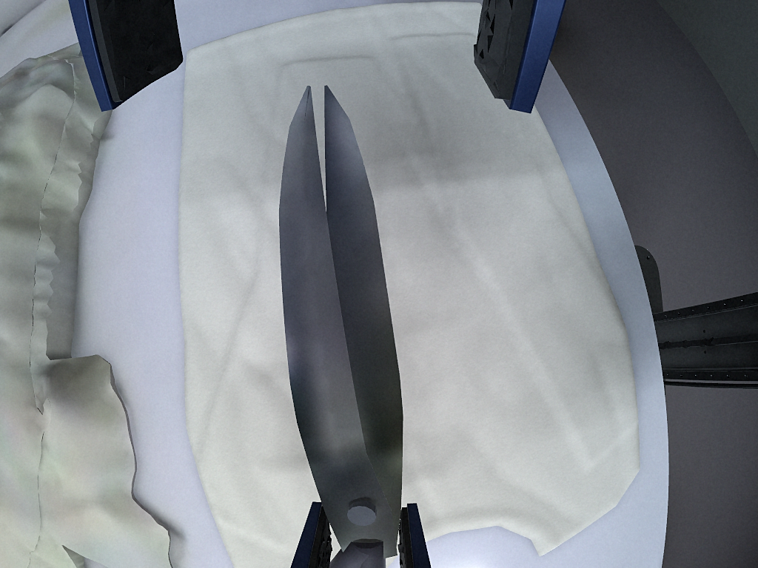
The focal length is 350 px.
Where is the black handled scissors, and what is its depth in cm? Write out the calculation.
Location: (356, 307)
Opposite edges: (285, 335), (391, 320)
Span in pixels = √((391 - 285)² + (335 - 320)²) = 107 px
Real span ≈ 3.2 cm
Distance = focal length × real span / span in pixels = 350 × 3.2 / 107 = 10.5 cm
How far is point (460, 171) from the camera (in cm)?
27.7
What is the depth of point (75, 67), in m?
0.260
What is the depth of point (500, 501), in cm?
22.9
